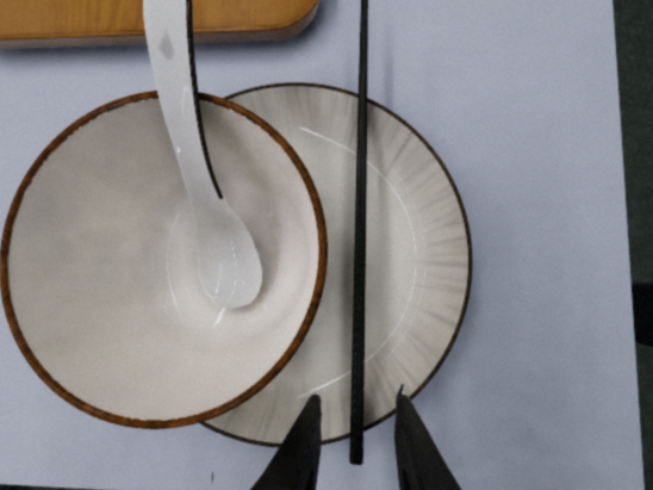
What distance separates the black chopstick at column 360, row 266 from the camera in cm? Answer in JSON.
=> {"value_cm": 12}
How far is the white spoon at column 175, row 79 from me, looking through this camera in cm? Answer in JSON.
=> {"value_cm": 9}
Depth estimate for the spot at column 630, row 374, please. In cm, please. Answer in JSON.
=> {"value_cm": 12}
